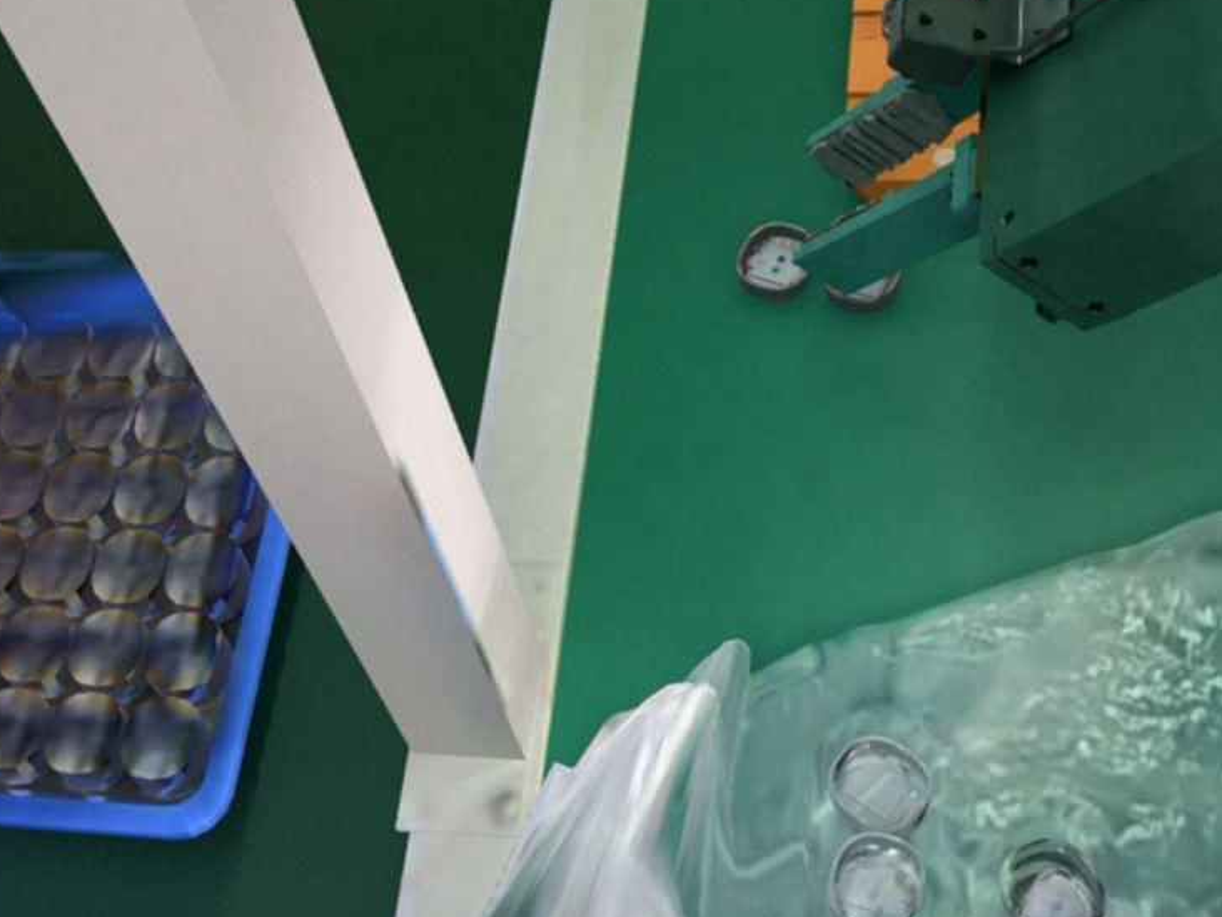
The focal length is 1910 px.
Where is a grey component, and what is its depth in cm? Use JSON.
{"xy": [880, 877], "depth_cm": 53.5}
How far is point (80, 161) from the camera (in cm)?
35.3
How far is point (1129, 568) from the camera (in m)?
0.573
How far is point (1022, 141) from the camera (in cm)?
52.0
